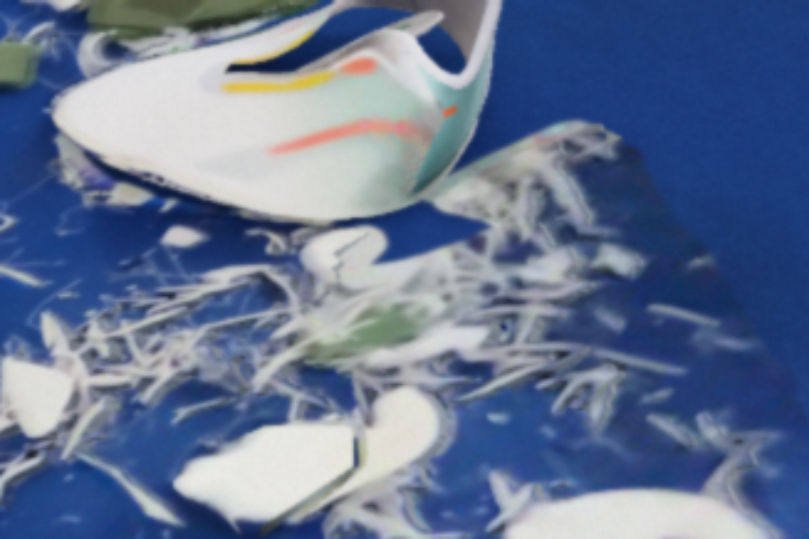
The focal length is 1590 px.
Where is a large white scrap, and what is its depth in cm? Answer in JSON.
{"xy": [243, 488], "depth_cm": 89.3}
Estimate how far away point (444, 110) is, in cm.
106.5
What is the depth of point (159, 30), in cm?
122.9
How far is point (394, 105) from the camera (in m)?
1.06
